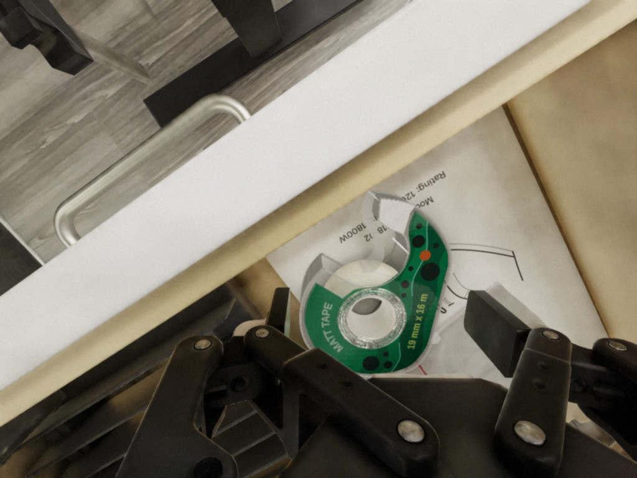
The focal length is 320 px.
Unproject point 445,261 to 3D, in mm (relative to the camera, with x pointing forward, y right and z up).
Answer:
(157, 62, -11)

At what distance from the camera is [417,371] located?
0.637 ft

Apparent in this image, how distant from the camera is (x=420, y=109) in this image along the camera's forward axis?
67mm

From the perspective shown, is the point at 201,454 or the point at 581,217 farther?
the point at 581,217

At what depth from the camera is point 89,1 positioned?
29.36 inches

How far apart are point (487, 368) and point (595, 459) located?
14.5cm

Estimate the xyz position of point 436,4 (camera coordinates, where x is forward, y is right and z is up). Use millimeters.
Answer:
(62, 23, 45)

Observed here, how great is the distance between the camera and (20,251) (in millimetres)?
905

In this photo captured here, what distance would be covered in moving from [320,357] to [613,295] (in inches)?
7.03

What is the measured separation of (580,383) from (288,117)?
0.12 meters

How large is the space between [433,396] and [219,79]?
793 mm

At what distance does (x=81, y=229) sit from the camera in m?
0.89

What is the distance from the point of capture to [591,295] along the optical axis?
19.3 centimetres

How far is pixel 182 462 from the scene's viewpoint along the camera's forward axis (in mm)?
64

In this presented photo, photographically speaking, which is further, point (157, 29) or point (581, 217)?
point (157, 29)

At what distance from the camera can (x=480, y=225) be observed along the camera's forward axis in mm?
178

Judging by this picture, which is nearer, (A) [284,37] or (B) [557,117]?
(B) [557,117]
